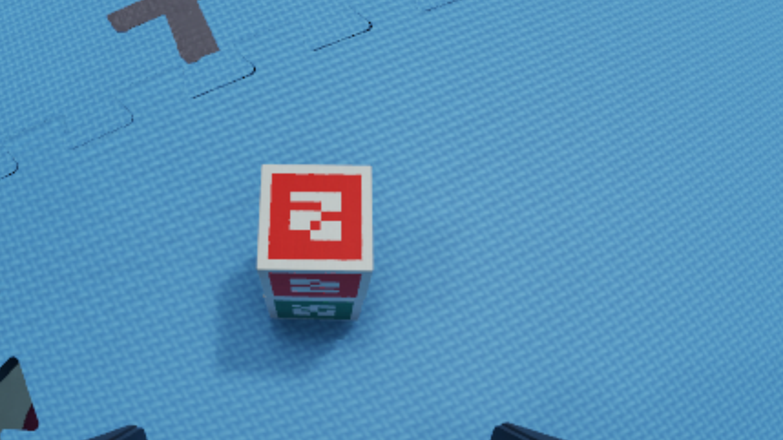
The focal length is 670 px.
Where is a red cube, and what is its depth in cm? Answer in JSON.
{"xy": [325, 258], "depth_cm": 18.7}
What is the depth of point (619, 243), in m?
0.254
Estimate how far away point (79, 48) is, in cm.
29.6
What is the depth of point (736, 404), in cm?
22.5
